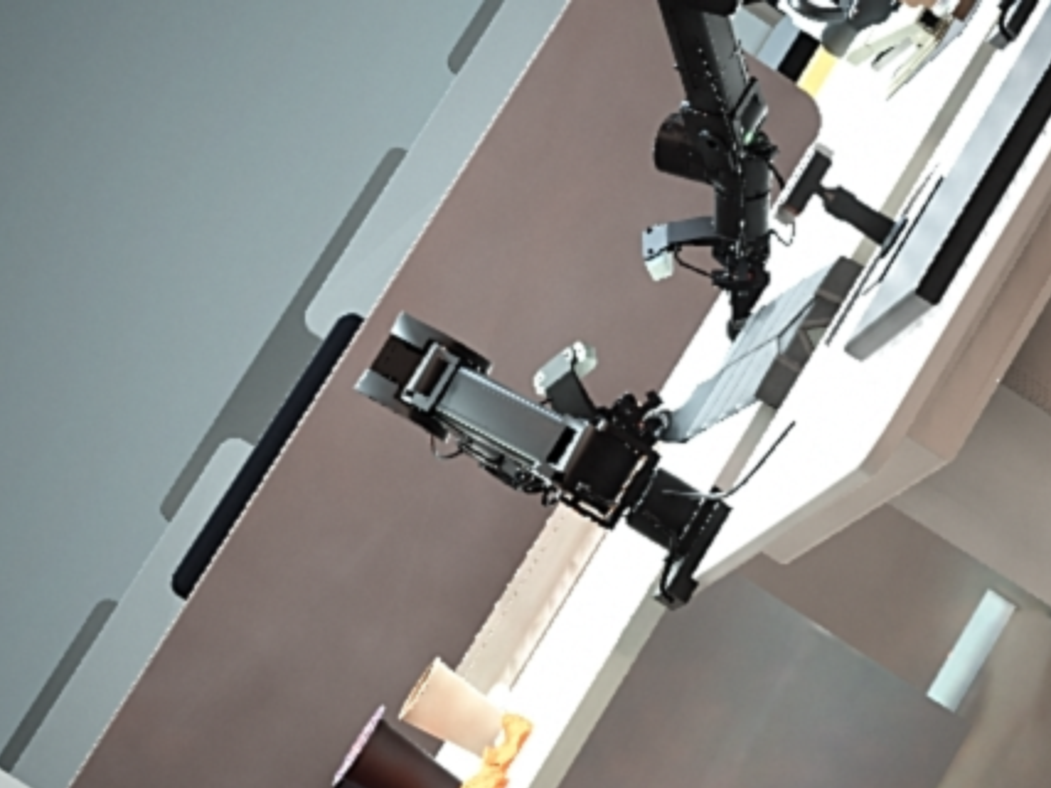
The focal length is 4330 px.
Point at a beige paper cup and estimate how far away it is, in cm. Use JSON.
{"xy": [461, 727], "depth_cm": 437.3}
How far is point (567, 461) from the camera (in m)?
3.760
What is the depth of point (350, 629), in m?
4.609
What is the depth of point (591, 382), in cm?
470.1
